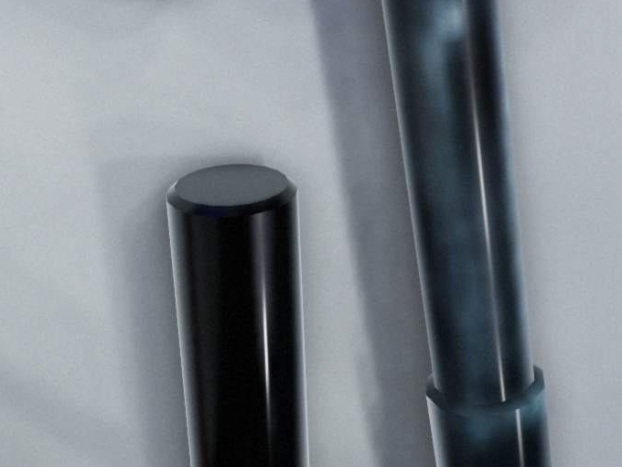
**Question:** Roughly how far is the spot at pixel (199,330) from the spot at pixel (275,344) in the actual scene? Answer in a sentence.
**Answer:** Between the spot at pixel (199,330) and the spot at pixel (275,344), the distance is 0.6 centimetres.

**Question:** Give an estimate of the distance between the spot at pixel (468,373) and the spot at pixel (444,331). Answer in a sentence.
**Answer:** The vector from the spot at pixel (468,373) to the spot at pixel (444,331) has a length of 0.4 centimetres.

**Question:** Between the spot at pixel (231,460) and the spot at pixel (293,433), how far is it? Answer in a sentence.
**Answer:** The distance of the spot at pixel (293,433) from the spot at pixel (231,460) is about 0.5 centimetres.

